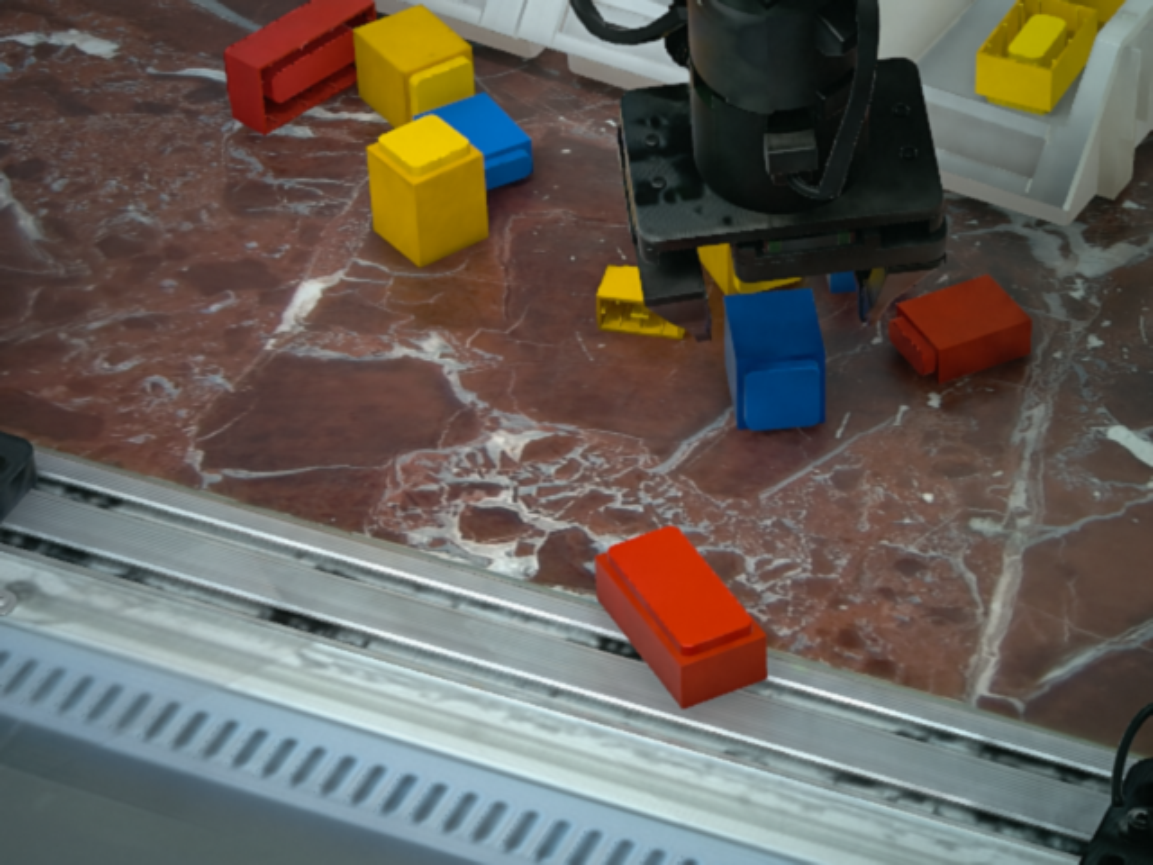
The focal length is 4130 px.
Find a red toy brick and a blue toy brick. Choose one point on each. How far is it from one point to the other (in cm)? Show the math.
Red toy brick: at (961, 314), depth ≈ 149.5 cm
Blue toy brick: at (766, 386), depth ≈ 145.6 cm
Offset across the image ≈ 7.7 cm
Depth offset = 149.5 - 145.6 = 3.9 cm
Straight-line distance = √(offset across the image² + depth offset²) = √(7.7² + 3.9²) = 8.6 cm
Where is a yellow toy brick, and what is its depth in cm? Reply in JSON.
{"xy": [1034, 81], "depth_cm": 160.3}
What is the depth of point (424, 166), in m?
1.54
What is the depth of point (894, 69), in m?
1.40
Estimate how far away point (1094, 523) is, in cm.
142.5
